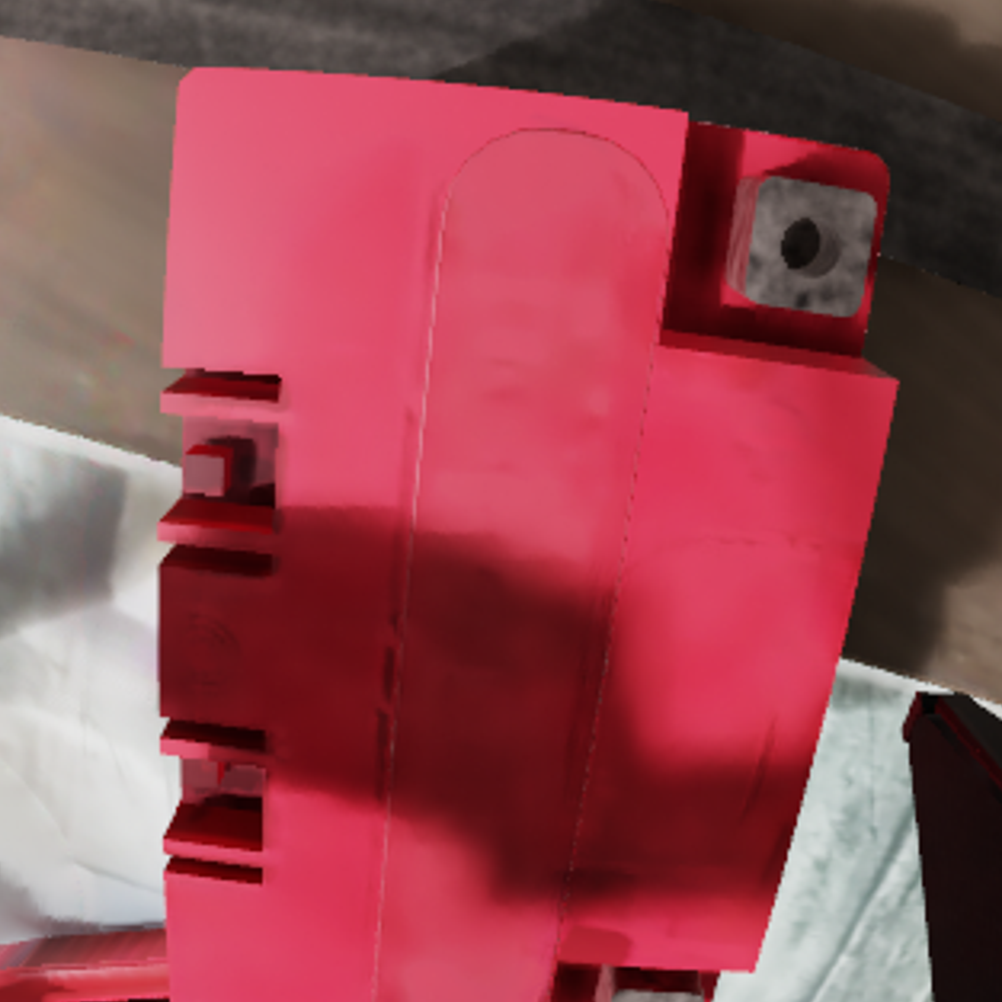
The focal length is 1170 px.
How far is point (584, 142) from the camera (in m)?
0.10
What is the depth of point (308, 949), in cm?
12.9
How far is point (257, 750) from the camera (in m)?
0.12
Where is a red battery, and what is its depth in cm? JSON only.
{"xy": [276, 603], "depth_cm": 11.4}
